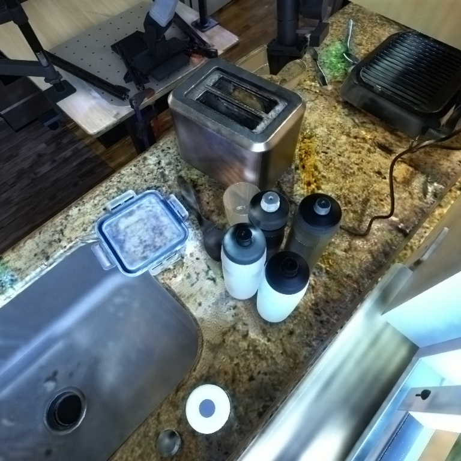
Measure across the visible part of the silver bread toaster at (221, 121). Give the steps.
Actual size ≈ 30.4 cm
Edges: (168, 97), (294, 155)
Size in the image = √((294 − 168)² + (155 − 97)²) = 139 px
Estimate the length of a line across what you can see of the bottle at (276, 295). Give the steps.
Actual size ≈ 7.0 cm
Edges: (258, 287), (296, 305)
Size in the image = √((296 − 258)² + (305 − 287)²) = 42 px
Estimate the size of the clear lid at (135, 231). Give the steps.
Actual size ≈ 22.2 cm
Edges: (95, 223), (187, 242)
Size in the image = √((187 − 95)² + (242 − 223)²) = 94 px
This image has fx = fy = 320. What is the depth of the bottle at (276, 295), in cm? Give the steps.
Distance from the camera = focal length × actual size / size in the image = 320 × 7.0 / 42 = 53.3 cm
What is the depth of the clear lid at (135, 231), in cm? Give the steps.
Distance from the camera = focal length × actual size / size in the image = 320 × 22.2 / 94 = 75.6 cm
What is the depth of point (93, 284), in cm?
90.9
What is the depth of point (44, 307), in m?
0.827
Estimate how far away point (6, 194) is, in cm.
190.3
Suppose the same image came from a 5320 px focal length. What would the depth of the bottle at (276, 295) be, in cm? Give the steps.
Distance from the camera = focal length × actual size / size in the image = 5320 × 7.0 / 42 = 886.7 cm
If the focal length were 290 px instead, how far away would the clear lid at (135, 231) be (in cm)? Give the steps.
Distance from the camera = focal length × actual size / size in the image = 290 × 22.2 / 94 = 68.5 cm
